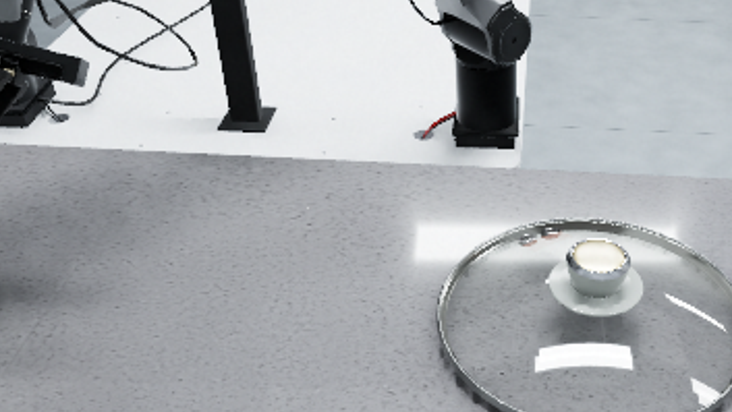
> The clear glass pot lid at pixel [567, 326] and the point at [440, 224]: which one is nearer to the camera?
the clear glass pot lid at pixel [567, 326]
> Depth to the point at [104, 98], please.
120.4 cm
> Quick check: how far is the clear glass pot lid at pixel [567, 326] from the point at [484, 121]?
45.9 cm
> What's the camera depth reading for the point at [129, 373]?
65.2 cm
